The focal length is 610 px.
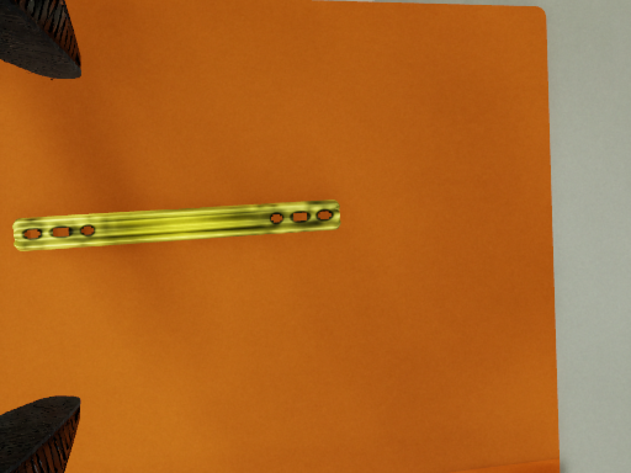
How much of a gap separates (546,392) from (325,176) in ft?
0.493

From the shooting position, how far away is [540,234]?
0.293m

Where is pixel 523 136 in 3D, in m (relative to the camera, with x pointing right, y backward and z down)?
(0.099, -0.291, -0.048)

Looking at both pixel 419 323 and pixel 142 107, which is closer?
pixel 142 107

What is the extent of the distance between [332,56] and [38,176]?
0.445ft

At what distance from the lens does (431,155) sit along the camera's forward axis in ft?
0.926

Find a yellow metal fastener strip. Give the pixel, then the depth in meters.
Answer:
(192, 224), 0.260 meters

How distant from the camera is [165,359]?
0.262 m

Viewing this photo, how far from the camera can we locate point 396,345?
0.281 meters

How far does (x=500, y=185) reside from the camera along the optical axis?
0.948 ft

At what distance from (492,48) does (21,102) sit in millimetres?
210

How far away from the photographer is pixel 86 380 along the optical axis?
256 millimetres

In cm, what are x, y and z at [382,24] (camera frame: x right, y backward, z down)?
(3.1, -27.7, -9.7)

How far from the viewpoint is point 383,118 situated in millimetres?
278

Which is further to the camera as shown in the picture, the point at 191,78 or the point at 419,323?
the point at 419,323

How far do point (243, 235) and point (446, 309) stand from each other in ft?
0.332

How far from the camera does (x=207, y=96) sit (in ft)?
0.862
